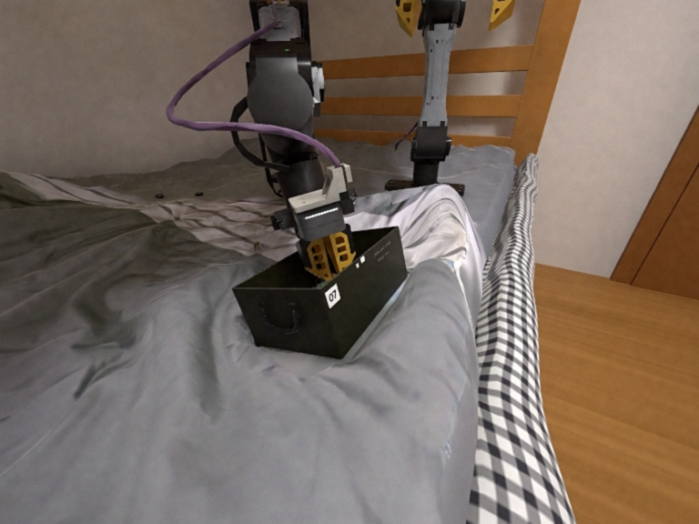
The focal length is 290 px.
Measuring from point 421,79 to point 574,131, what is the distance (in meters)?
0.680

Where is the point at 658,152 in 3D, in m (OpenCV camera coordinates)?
(1.150, -0.408, 1.090)

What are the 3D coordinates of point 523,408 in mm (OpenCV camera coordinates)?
(140, 118, 236)

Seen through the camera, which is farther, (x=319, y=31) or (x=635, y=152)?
(x=319, y=31)

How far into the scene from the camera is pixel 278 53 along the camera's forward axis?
32.4cm

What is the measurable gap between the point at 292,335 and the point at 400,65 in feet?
4.339

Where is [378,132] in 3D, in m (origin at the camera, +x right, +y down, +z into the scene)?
(0.137, -0.619, 1.399)

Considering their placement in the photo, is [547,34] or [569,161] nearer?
[547,34]

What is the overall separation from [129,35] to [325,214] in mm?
1255

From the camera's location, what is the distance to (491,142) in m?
1.190

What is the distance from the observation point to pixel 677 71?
0.982 meters

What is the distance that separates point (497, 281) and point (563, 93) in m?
1.200

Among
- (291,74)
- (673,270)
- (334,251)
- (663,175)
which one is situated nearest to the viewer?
(291,74)

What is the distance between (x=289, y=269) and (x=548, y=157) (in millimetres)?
1364

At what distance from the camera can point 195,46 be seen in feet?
3.878

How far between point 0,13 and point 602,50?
1.826m

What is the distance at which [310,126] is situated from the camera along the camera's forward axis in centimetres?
28.3

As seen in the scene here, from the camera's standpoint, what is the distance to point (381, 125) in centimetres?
154.9

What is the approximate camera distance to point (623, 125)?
110.3cm

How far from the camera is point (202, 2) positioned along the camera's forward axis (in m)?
1.167

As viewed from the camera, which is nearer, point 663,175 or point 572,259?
point 663,175

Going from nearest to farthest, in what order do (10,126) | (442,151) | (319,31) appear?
(442,151), (10,126), (319,31)

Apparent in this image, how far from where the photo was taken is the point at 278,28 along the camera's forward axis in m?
0.376
